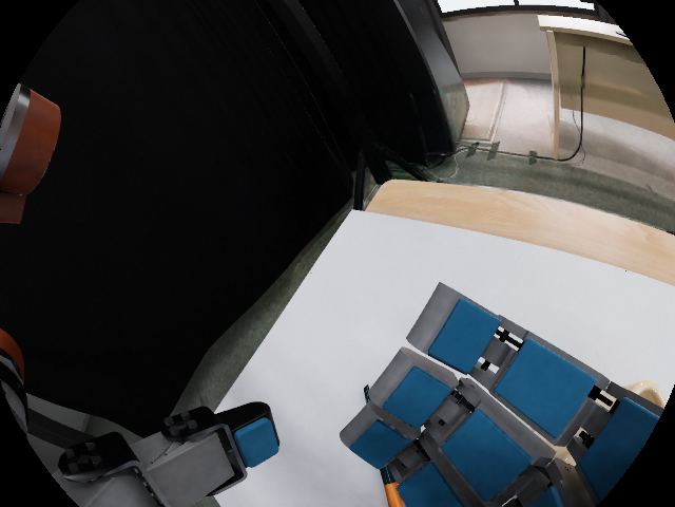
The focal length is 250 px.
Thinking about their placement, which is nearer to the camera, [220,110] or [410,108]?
[220,110]

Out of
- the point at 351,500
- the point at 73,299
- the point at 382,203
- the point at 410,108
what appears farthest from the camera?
the point at 410,108

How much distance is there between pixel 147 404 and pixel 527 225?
5.077 feet

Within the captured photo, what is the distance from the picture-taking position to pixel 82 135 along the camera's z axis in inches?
16.69

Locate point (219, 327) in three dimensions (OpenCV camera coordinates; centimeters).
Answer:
(-57.7, 36.5, 109.3)

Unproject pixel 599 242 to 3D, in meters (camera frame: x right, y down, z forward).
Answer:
(0.325, -0.014, 0.186)

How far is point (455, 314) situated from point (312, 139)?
3.655 feet

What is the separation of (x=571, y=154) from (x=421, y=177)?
987mm

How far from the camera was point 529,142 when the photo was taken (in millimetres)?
1121

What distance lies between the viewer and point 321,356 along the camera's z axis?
273 mm

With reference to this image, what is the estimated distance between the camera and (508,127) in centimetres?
128.0

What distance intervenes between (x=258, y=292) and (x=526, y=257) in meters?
1.108

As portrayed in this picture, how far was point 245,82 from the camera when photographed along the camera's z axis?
2.511 feet

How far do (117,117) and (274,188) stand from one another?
27.42 inches

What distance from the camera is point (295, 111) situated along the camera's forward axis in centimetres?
93.9

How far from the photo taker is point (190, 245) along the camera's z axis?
0.840 metres

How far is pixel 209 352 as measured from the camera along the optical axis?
1.358m

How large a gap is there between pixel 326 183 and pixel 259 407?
1128 millimetres

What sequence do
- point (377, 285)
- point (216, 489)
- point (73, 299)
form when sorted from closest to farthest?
point (216, 489)
point (377, 285)
point (73, 299)

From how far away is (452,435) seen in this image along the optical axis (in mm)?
69

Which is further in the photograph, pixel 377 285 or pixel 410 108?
pixel 410 108

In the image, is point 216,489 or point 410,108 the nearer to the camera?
point 216,489

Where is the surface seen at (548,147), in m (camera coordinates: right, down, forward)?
(1.277, -0.640, 1.025)
